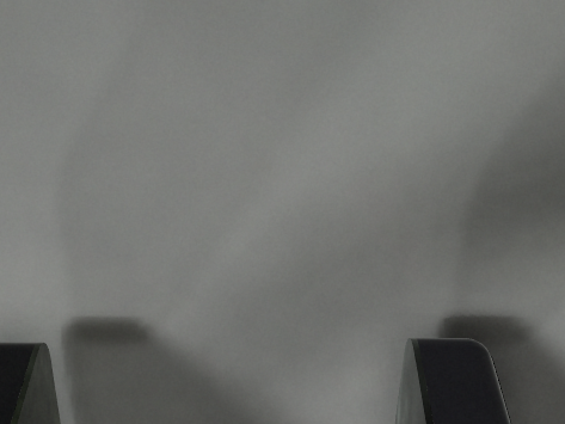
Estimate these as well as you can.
sideways offset point (466,51) vs gripper
right 2.0 cm
how far in front of the tool tip is point (466,51), along the approach
0.9 cm
